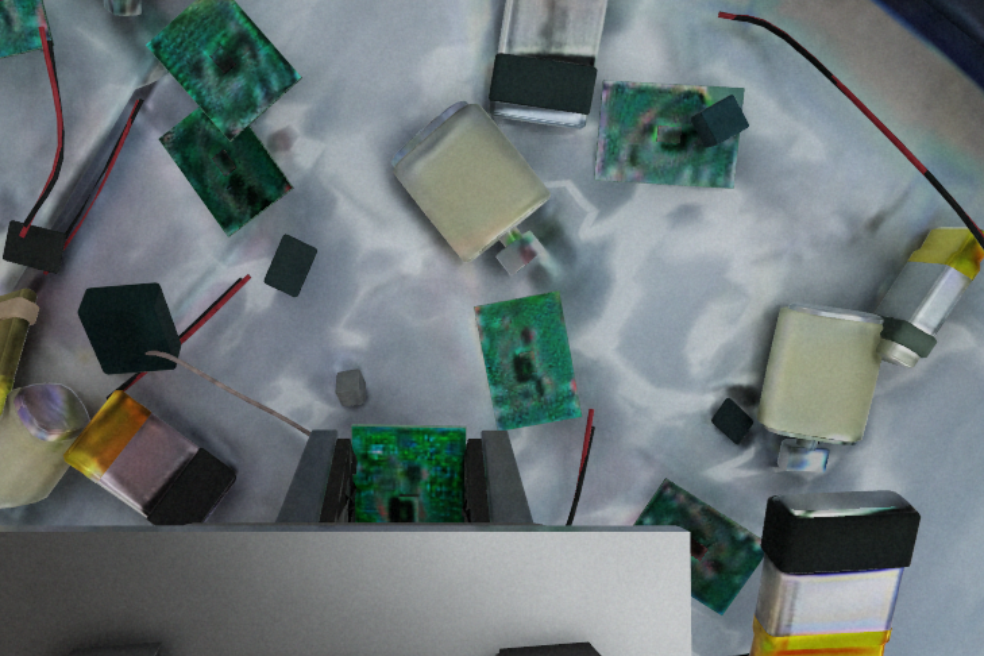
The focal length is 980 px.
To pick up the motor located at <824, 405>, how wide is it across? around 20 mm
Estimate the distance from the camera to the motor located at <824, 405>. around 185 mm
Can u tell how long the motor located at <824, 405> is around 33 mm
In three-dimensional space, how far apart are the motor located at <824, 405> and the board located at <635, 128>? around 64 mm
